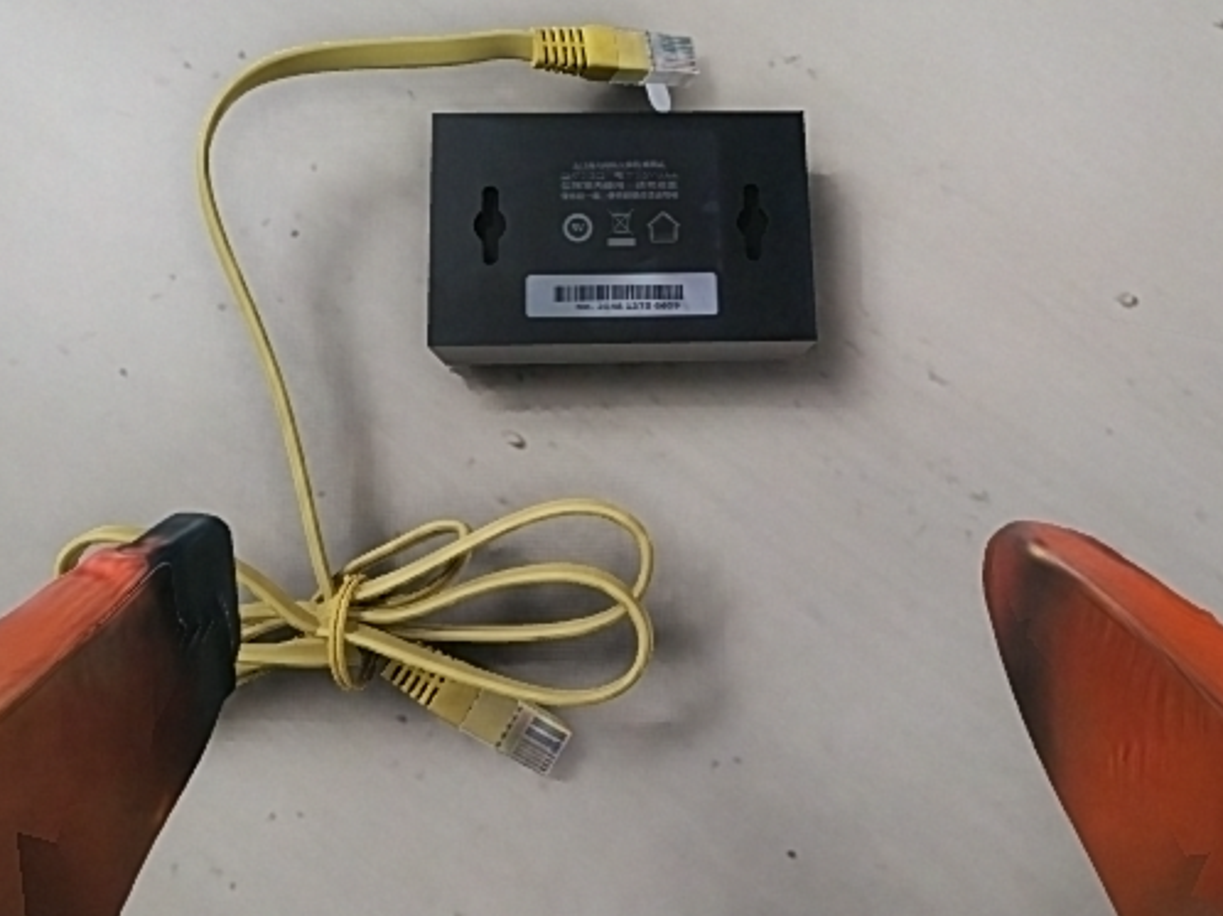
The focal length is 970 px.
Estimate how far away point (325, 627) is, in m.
0.190
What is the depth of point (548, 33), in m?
0.220
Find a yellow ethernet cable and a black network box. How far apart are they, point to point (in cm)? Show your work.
Yellow ethernet cable: at (669, 60), depth ≈ 23.1 cm
Black network box: at (725, 261), depth ≈ 20.9 cm
Gap in the image plane ≈ 5.1 cm
Depth gap = 23.1 − 20.9 = 2.2 cm
Total distance = √(gap in the image plane² + depth gap²) = √(5.1² + 2.2²) = 5.6 cm
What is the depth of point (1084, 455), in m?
0.227
